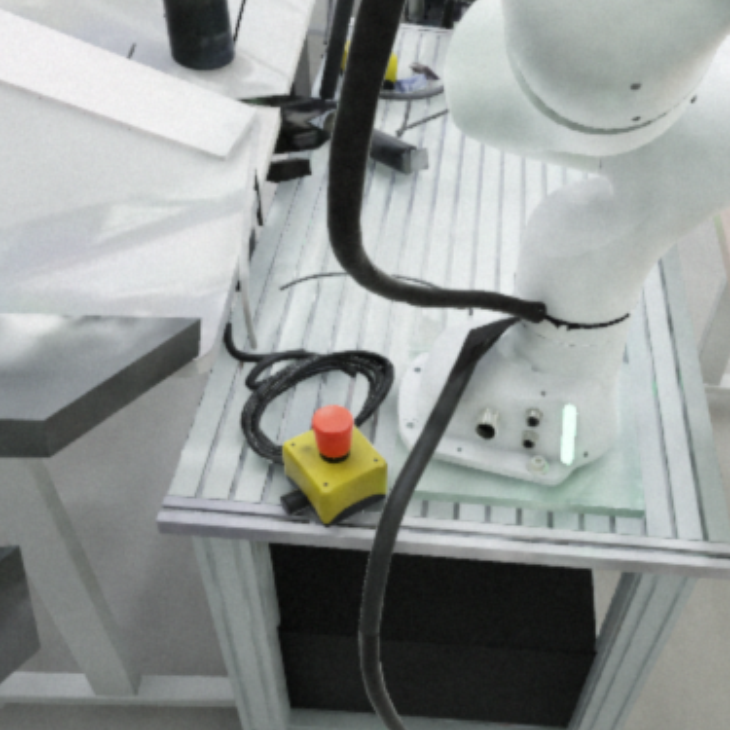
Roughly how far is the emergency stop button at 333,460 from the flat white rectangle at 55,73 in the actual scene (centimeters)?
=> Approximately 69.2 centimetres
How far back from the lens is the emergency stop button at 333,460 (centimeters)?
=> Approximately 77.3 centimetres
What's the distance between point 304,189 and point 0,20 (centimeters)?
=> Approximately 46.1 centimetres
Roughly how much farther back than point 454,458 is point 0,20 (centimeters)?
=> Approximately 47.4 centimetres
